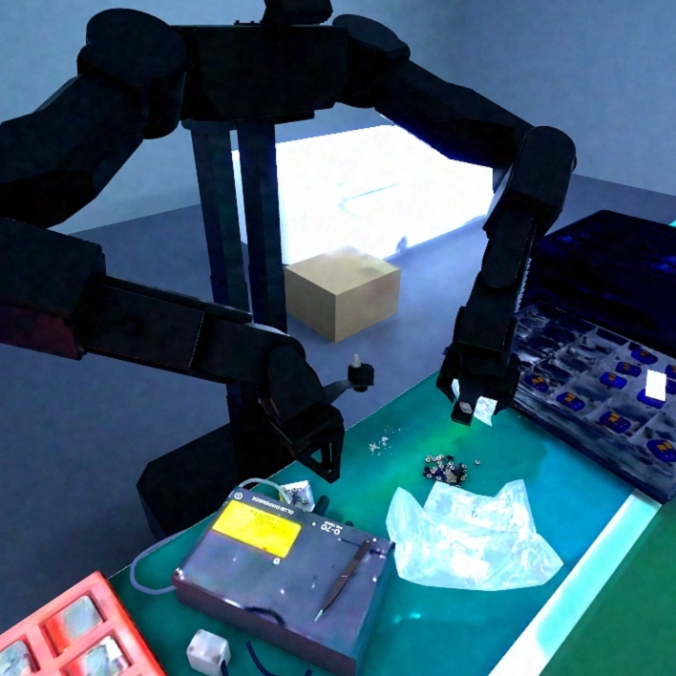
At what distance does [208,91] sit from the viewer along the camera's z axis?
2.206 feet

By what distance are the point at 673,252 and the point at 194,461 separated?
4.500 ft

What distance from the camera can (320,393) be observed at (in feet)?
1.783

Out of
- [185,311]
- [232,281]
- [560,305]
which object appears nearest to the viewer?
[185,311]

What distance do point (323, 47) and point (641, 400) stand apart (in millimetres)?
785

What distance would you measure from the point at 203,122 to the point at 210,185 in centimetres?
11.6

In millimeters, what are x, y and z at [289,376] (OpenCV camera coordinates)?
(-52, 42, 522)

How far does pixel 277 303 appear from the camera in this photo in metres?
1.093

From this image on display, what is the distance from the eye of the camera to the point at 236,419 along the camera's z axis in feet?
4.016

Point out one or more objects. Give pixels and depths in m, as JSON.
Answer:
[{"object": "tweezers", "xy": [338, 584], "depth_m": 0.565}, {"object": "dispenser control box", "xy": [246, 556], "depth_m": 0.600}, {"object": "large clear plastic bag", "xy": [481, 558], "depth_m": 0.633}]

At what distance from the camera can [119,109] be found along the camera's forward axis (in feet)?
1.882

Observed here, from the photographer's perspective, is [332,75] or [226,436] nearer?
[332,75]

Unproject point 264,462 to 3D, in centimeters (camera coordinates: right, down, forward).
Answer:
(-20.0, 33.6, 130.6)

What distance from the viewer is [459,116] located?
2.568 ft

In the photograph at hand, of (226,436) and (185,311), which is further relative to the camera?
(226,436)

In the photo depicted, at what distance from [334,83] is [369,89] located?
0.076 meters

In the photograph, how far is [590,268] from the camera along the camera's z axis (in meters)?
1.042

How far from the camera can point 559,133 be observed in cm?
75.9
